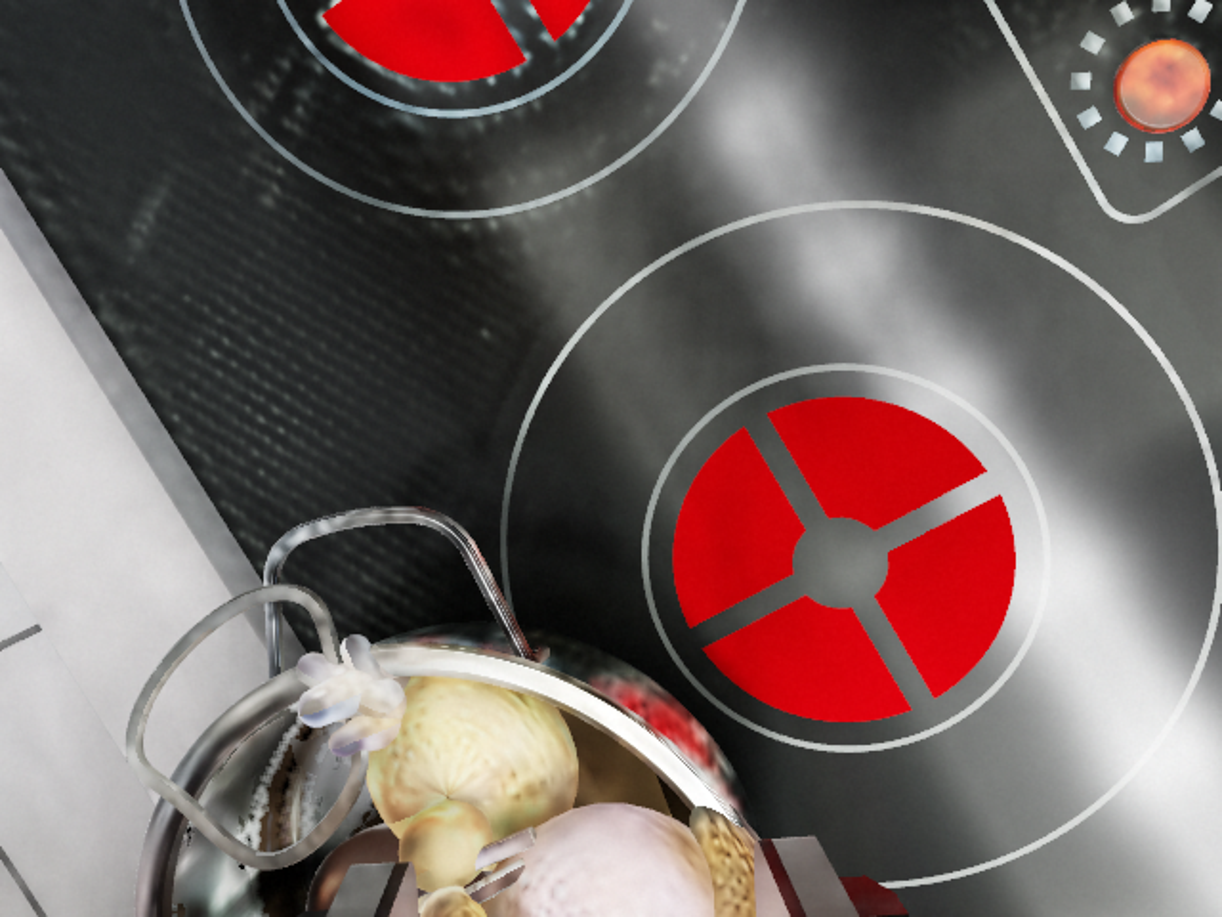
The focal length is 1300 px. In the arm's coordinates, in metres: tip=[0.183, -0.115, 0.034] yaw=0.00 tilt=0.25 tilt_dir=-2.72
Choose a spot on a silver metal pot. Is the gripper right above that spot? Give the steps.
Silver metal pot: at (697, 782)
Spot straight below the gripper: (612, 894)
Error right in the picture ≈ 0.008 m
Error up in the picture ≈ 0.008 m
Picture right, in the arm's axes = (cos(yaw), sin(yaw)) = (cos(0.00), sin(0.00)) = (1.000, 0.000)
Picture up, in the arm's axes = (-sin(yaw), cos(yaw)) = (0.000, 1.000)
Move = error right * picture right + error up * picture up = 0.008 * (1.000, 0.000) + 0.008 * (0.000, 1.000) = (0.008, 0.008) m
Goal = tip + move = (0.183, -0.115) + (0.008, 0.008) = (0.191, -0.107) m
Length of the move = sqrt(0.008^2 + 0.008^2) = 0.011 m
Lined up (within 0.02 m)? 0.011 < 0.02, so yes
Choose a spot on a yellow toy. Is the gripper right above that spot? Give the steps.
Yellow toy: at (443, 767)
Spot straight below the gripper: (612, 894)
Error right in the picture ≈ -0.025 m
Error up in the picture ≈ 0.011 m
Picture right, in the arm's axes = (cos(yaw), sin(yaw)) = (cos(0.00), sin(0.00)) = (1.000, 0.000)
Picture up, in the arm's axes = (-sin(yaw), cos(yaw)) = (0.000, 1.000)
Move = error right * picture right + error up * picture up = -0.025 * (1.000, 0.000) + 0.011 * (0.000, 1.000) = (-0.025, 0.011) m
Goal = tip + move = (0.183, -0.115) + (-0.025, 0.011) = (0.158, -0.104) m
Length of the move = sqrt((-0.025)^2 + 0.011^2) = 0.027 m
Lined up (within 0.02 m)? 0.027 >= 0.02, so no
